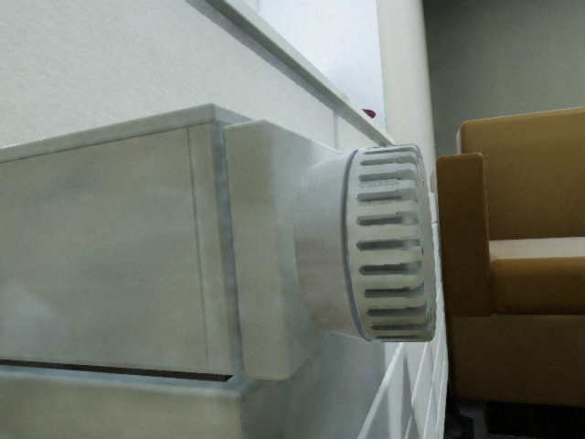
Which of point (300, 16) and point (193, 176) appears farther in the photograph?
point (300, 16)

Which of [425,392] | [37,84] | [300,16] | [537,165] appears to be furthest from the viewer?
[537,165]

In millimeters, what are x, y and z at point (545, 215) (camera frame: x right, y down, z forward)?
(850, -14, 1414)

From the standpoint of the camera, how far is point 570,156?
1.386m

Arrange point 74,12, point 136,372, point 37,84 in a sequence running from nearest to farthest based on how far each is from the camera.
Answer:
point 136,372 → point 37,84 → point 74,12

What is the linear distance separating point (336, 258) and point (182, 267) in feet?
0.133

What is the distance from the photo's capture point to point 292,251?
113 mm

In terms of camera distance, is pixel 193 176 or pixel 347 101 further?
pixel 347 101

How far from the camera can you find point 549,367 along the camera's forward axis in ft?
3.169

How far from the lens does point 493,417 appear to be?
1026 millimetres

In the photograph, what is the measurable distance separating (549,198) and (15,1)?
156.9 centimetres

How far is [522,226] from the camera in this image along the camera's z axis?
1.436 metres

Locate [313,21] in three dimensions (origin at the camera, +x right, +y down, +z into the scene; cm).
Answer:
(6.3, -60.8, 129.2)

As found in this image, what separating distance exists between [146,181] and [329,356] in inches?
4.17

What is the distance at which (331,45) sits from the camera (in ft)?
4.180

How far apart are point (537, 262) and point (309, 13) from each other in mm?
954

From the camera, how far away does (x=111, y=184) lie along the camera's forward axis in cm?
11.9

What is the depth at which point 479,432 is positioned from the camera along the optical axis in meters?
1.000

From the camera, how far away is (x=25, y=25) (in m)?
0.192

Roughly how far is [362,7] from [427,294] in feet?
4.285

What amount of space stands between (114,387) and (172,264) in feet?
0.139

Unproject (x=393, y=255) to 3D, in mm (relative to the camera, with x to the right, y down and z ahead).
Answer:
(25, 9, 102)

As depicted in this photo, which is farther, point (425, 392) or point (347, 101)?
point (347, 101)
